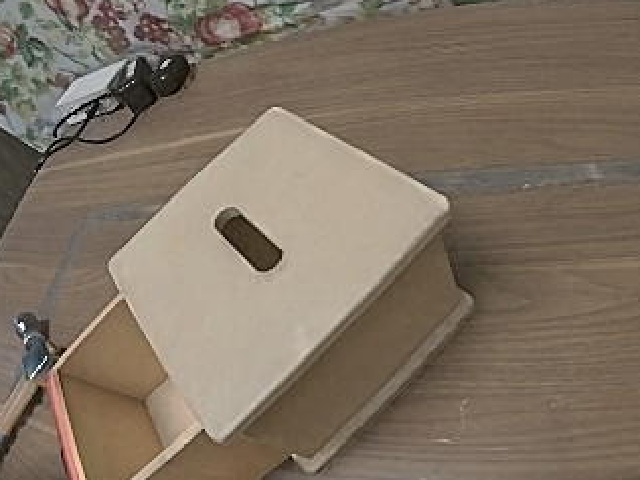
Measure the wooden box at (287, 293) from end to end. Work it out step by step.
True size ≈ 14.9 cm
Opposite edges: (182, 398), (407, 174)
Size in the image = √((407 - 182)² + (398 - 174)²) = 317 px
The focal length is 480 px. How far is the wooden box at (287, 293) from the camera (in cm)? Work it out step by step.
Depth = focal length × true size / size in the image = 480 × 14.9 / 317 = 22.6 cm
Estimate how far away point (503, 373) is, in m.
0.27
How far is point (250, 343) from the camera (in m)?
0.20
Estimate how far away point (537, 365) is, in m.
0.26
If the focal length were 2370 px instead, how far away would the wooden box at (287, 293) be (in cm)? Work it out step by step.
Depth = focal length × true size / size in the image = 2370 × 14.9 / 317 = 111.4 cm
